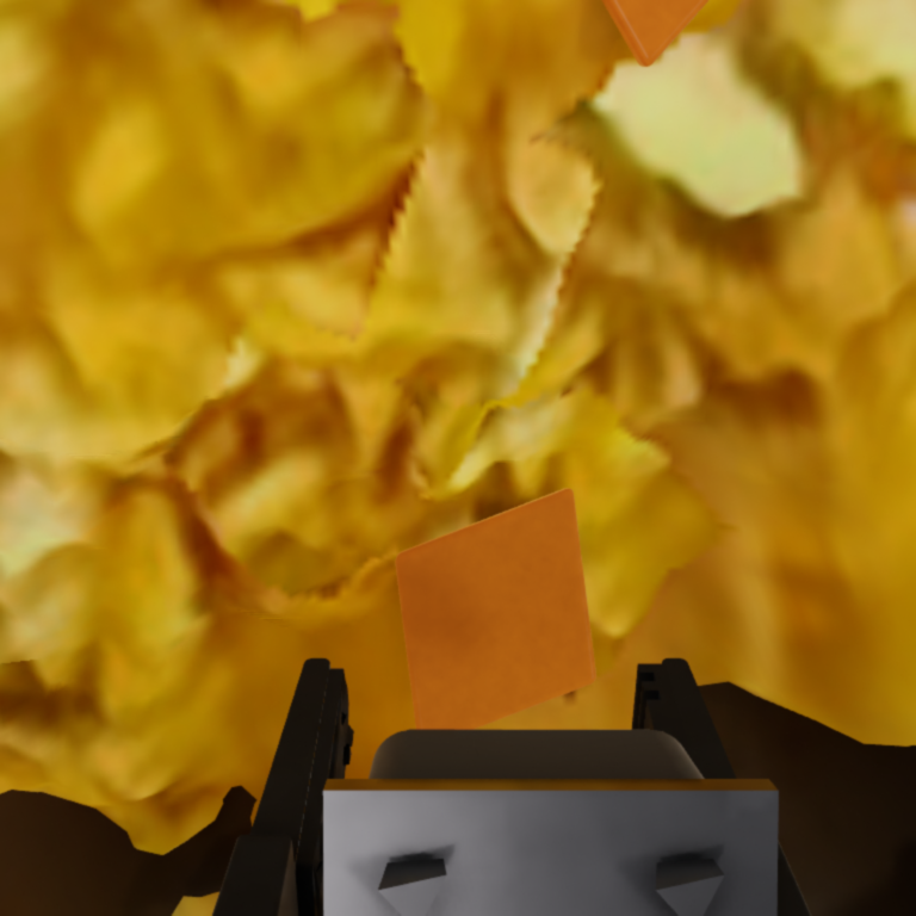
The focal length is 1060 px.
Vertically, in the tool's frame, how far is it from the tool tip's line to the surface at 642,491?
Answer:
Around 9 millimeters up, I think.
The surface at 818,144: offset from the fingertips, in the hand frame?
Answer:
It's 51 millimeters to the right, 72 millimeters up and 47 millimeters forward.
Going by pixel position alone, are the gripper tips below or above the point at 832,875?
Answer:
In the photo, the gripper tips are above the point at 832,875.
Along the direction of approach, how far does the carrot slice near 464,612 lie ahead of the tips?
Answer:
27 millimeters in the pointing direction.
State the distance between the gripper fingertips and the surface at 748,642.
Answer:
Something like 48 millimeters.
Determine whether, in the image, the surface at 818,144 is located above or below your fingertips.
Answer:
In the image, the surface at 818,144 is above the fingertips.
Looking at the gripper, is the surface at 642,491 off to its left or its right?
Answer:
I'd say right.
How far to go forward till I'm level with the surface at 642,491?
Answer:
Something like 49 millimeters.
